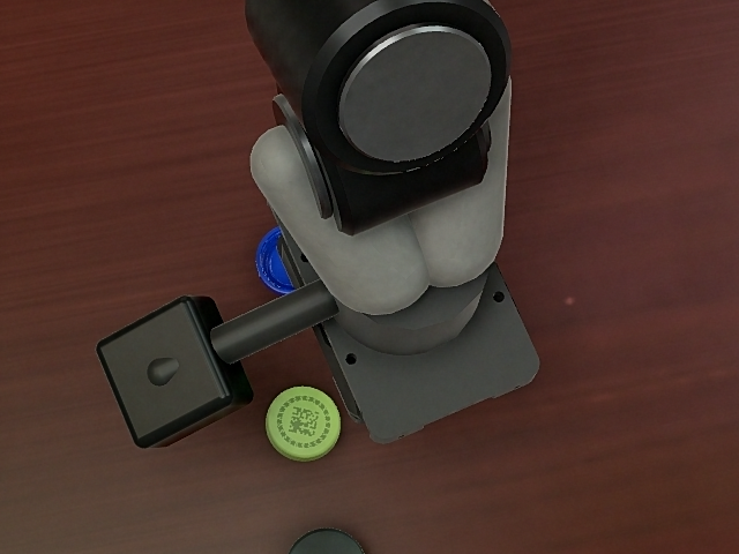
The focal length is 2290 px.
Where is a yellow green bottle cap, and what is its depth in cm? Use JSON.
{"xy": [306, 418], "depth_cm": 94.0}
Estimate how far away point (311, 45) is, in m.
0.632
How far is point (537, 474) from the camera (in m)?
0.950
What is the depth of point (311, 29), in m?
0.634
